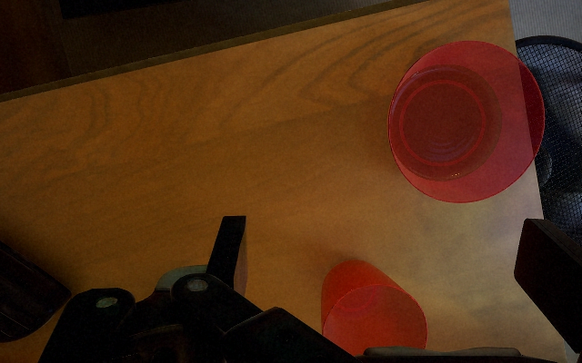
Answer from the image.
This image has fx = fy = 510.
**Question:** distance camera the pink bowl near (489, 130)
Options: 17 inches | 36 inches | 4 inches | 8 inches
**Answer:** 17 inches

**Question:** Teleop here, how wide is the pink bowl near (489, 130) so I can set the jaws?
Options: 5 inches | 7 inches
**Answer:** 5 inches

